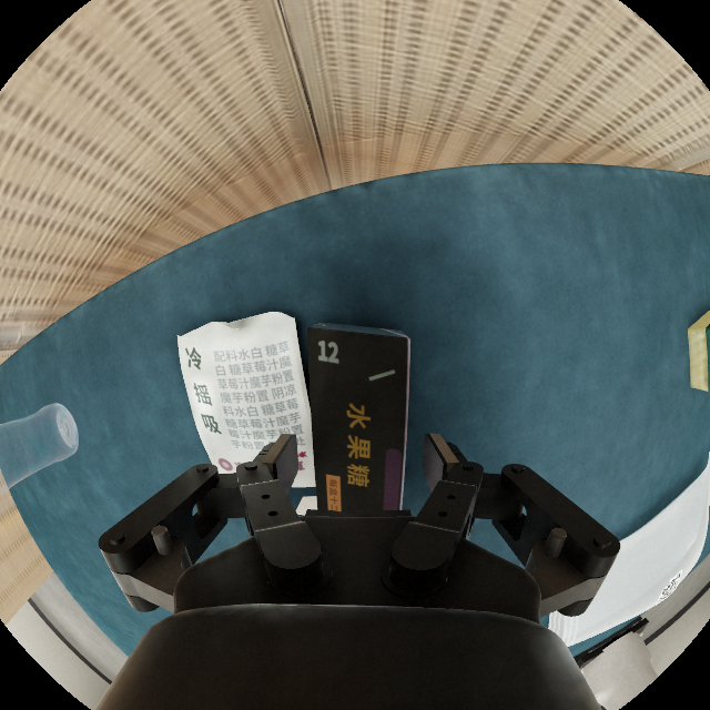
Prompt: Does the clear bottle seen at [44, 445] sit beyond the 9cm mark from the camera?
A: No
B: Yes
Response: B

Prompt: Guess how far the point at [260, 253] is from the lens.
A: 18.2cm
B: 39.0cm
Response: A

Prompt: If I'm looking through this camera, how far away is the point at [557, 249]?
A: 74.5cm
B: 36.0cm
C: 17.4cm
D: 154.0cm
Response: C

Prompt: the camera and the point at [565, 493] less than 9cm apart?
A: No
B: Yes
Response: A

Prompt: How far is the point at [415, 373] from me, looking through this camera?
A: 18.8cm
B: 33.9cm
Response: A

